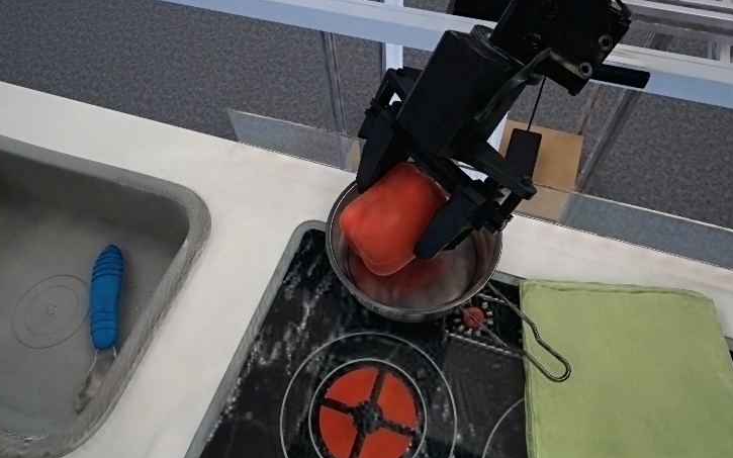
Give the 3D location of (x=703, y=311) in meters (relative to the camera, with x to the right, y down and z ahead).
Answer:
(0.182, 0.045, 0.284)

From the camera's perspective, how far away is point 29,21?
153.6cm

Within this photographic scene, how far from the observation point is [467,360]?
0.28m

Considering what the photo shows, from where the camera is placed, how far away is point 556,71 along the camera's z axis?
21.9 centimetres

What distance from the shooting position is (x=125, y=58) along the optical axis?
1.43 meters

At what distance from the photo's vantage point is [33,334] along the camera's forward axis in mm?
380

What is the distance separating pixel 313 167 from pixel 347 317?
0.11m

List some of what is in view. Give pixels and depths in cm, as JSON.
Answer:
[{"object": "blue-handled spoon", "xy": [104, 354], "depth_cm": 36.3}]

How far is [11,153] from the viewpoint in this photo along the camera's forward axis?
376 millimetres

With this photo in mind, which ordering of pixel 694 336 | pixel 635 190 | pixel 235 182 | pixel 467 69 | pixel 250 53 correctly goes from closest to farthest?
1. pixel 467 69
2. pixel 694 336
3. pixel 235 182
4. pixel 635 190
5. pixel 250 53

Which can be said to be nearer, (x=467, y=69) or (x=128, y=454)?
(x=467, y=69)

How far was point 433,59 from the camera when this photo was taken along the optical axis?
220 mm

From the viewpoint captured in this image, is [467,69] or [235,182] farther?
[235,182]

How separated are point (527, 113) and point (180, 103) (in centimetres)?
86.7

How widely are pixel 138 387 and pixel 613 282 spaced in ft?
0.91

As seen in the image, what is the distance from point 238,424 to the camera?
27.3 centimetres

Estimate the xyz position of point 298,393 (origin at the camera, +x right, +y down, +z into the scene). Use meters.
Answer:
(-0.036, 0.088, 0.279)

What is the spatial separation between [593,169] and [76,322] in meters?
0.75
